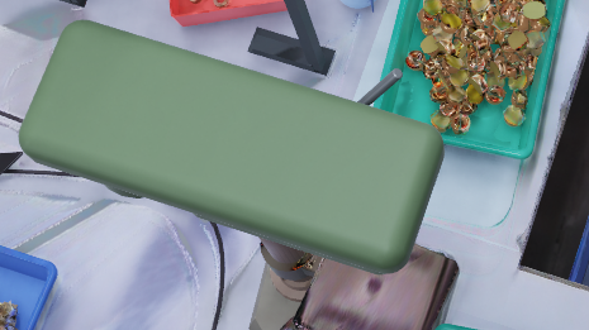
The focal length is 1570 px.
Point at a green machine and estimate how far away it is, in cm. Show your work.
Pixel: (190, 114)
Edge pixels: (20, 128), (419, 228)
Apparent size = √((419 − 20)² + (228 − 128)²) = 411 px
Physical size ≈ 42.6 cm
Distance = focal length × physical size ÷ apparent size = 1570 × 42.6 ÷ 411 = 162.7 cm
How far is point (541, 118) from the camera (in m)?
2.390
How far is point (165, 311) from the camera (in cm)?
231.7
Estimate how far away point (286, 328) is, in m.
2.265
